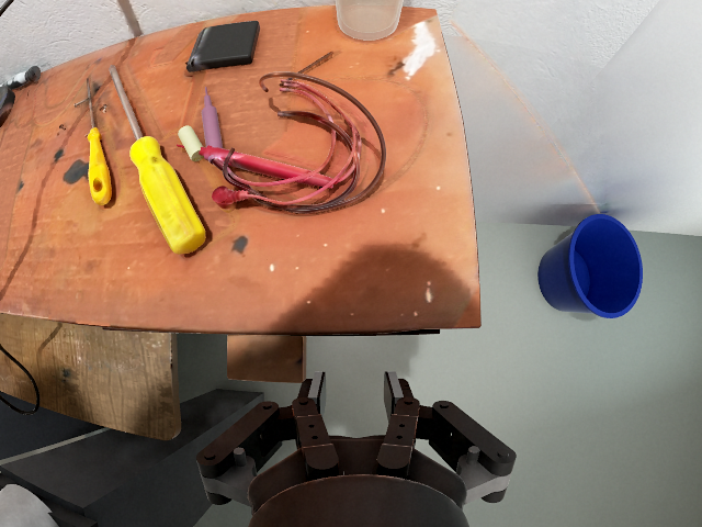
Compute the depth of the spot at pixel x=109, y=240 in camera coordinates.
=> 23.4 centimetres
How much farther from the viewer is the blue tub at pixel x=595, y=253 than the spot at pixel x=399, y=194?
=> 66.2 centimetres
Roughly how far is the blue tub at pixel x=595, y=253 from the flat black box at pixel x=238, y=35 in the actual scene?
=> 108.6 centimetres
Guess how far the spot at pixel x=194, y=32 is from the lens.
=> 27.6 centimetres
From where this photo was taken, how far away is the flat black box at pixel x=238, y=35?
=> 25.6 centimetres
